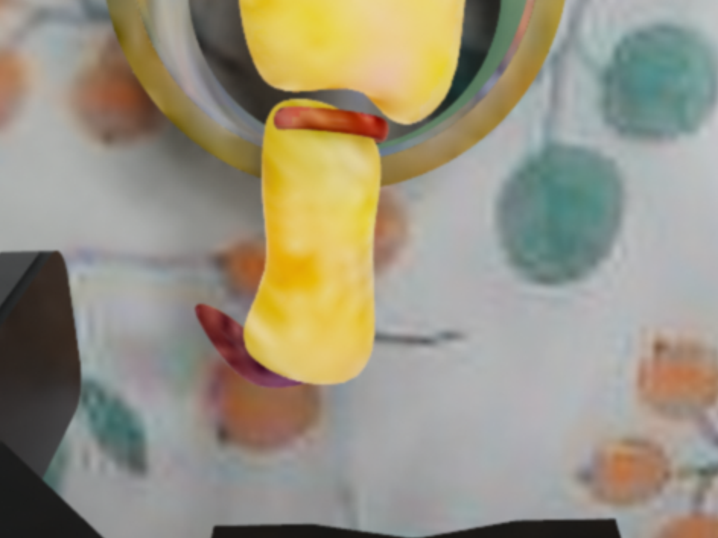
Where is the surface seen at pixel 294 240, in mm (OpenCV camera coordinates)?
(-12, -5, 220)

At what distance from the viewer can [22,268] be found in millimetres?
137

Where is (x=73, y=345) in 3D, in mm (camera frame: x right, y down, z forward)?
(-36, 10, 149)

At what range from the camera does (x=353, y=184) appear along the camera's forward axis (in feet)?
0.715

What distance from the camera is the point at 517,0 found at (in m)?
0.245

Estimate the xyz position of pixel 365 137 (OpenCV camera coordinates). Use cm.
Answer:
(0.1, -2.5, 22.3)

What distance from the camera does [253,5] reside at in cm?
21.6

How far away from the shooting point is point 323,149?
0.715 ft

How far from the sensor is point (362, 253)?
0.221 metres

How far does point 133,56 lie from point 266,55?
31 mm

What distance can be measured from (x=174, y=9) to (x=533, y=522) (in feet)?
0.651

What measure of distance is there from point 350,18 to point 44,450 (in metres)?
0.103

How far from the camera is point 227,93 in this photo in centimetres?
28.8

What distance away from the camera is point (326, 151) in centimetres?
21.8

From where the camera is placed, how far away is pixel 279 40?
0.701ft
